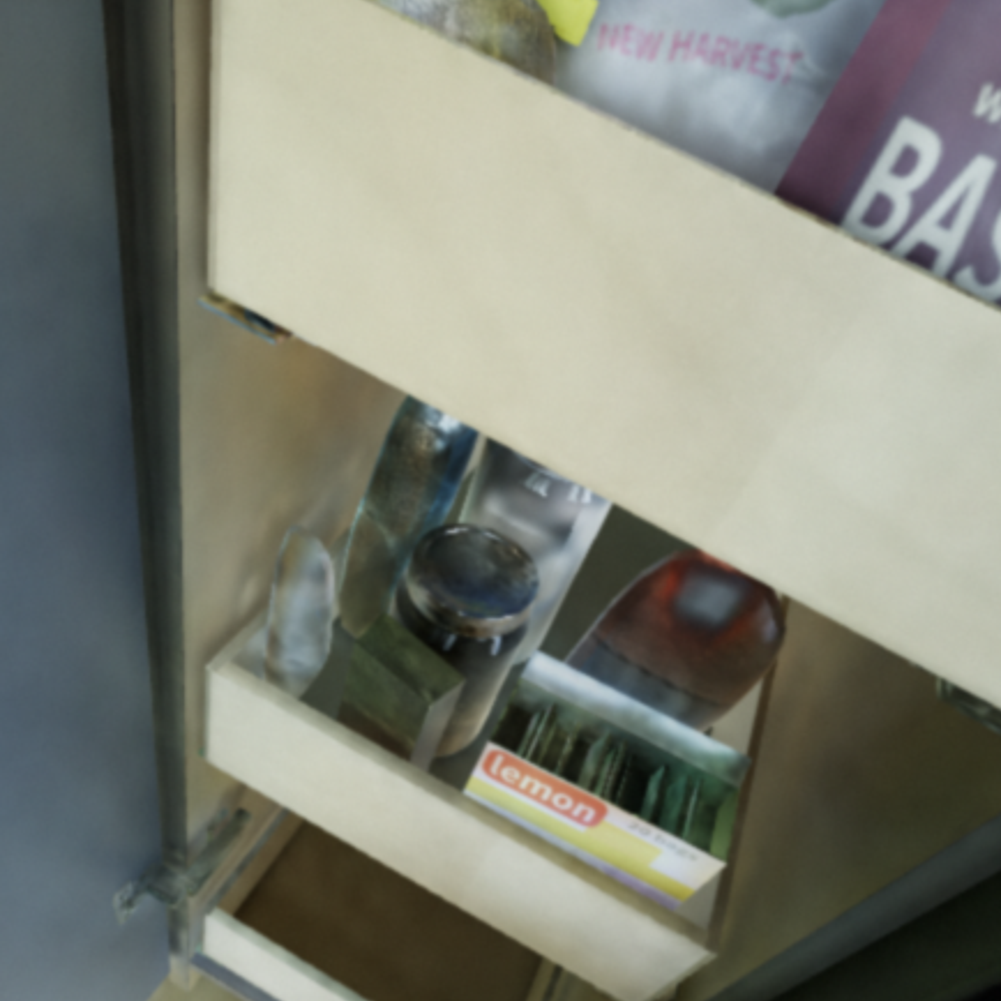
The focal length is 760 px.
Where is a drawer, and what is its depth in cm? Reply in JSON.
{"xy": [942, 450], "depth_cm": 21.3}
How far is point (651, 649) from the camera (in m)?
0.480
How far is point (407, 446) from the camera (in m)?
0.439
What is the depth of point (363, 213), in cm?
23.7
